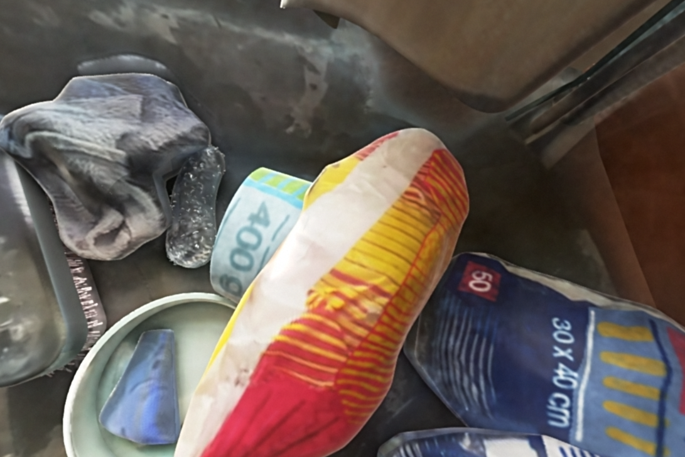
<question>0.09 m of clearance, enough for the grey rag?</question>
<answer>Nope.</answer>
<question>What is the distance between the camera and the grey scrub brush?</question>
<answer>Approx. 0.157 m.</answer>
<question>Compute the depth of the grey rag in camera coordinates.</question>
<answer>Approx. 0.169 m.</answer>
